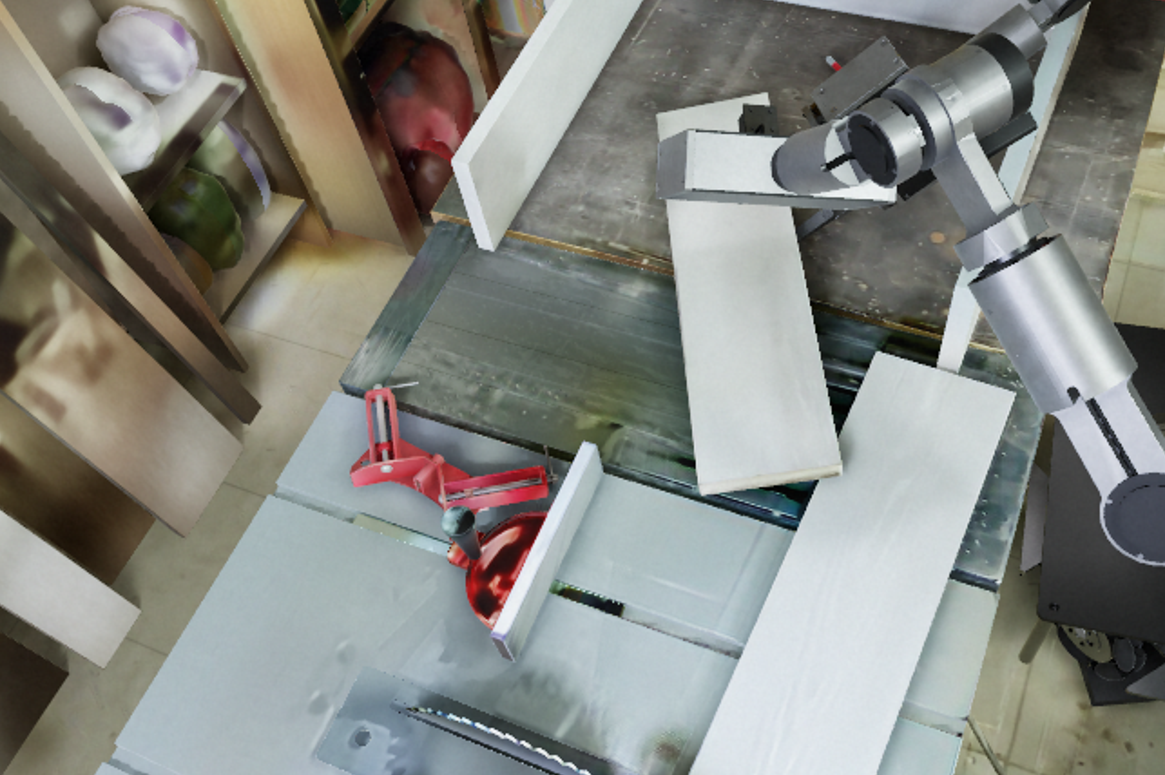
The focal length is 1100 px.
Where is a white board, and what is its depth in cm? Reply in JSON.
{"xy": [821, 690], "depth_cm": 84.7}
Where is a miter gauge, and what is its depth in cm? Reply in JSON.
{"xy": [517, 553], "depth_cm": 95.4}
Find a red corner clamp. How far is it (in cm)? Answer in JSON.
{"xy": [481, 489], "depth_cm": 98.2}
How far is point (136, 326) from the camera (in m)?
2.319
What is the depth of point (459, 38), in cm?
242.0
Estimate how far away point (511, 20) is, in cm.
271.1
